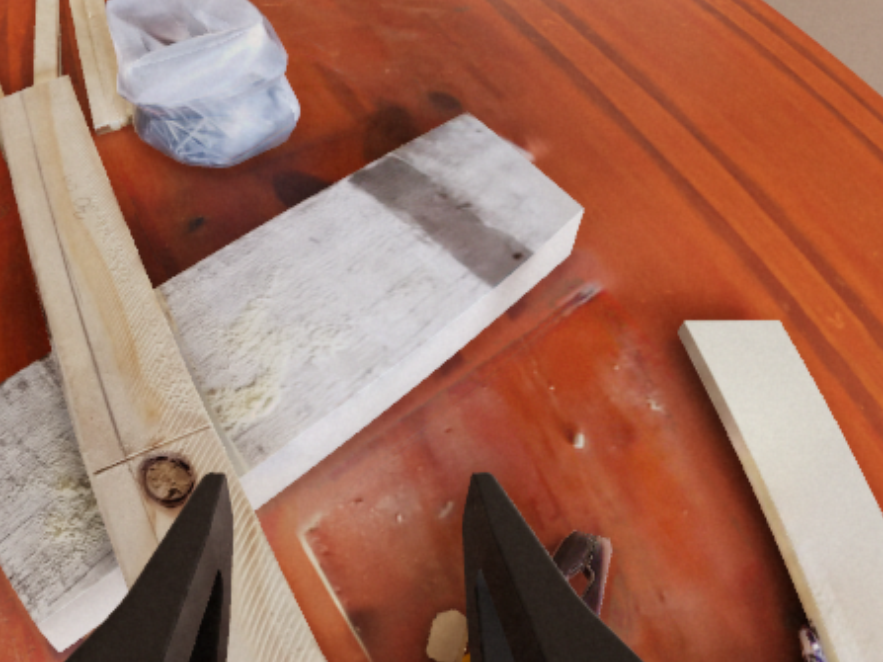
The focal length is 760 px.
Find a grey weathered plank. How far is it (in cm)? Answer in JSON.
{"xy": [346, 346], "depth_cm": 29.1}
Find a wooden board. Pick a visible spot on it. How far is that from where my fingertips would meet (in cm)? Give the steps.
Where the fingertips would meet: pixel (348, 497), depth ≈ 12.0 cm
Wooden board: pixel (78, 238), depth ≈ 33.0 cm
Forward = object depth - fingertip depth = 33.0 - 12.0 = 21.0 cm
Right of the fingertips ≈ -11.9 cm
Down from the fingertips ≈ -6.3 cm
Total distance = sqrt(forward^2 + right^2 + down^2) = sqrt(21.0^2 + (-11.9)^2 + (-6.3)^2) = 24.9 cm
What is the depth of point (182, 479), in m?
0.239
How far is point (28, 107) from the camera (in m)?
0.426
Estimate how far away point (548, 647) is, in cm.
7.6
